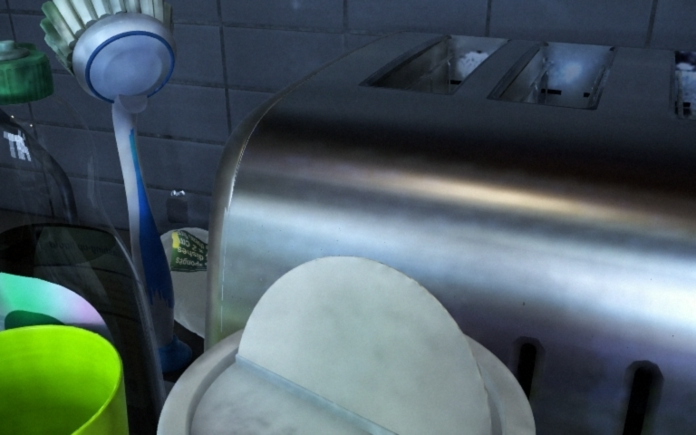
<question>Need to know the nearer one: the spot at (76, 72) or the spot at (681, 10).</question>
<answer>the spot at (76, 72)</answer>
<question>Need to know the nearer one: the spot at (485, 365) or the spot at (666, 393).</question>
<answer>the spot at (485, 365)</answer>
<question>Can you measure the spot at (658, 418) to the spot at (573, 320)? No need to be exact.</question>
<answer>approximately 0.04 meters</answer>
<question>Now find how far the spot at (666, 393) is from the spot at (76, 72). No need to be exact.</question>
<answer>approximately 0.27 meters</answer>
